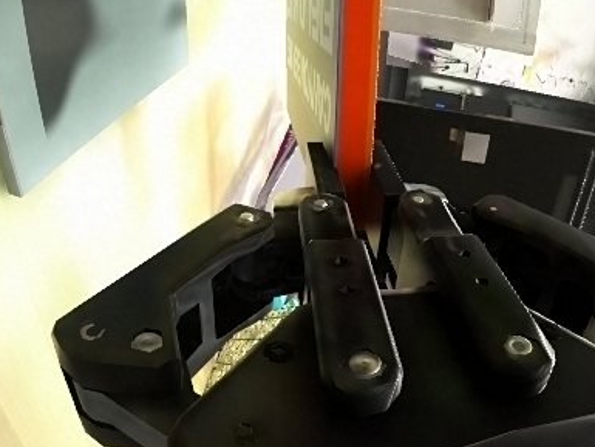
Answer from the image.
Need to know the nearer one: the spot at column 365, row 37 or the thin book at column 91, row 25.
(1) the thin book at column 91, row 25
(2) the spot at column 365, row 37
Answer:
2
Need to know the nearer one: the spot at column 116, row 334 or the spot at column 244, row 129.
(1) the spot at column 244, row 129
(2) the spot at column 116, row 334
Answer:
2
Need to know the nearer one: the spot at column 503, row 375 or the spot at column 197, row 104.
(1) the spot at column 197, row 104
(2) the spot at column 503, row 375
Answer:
2
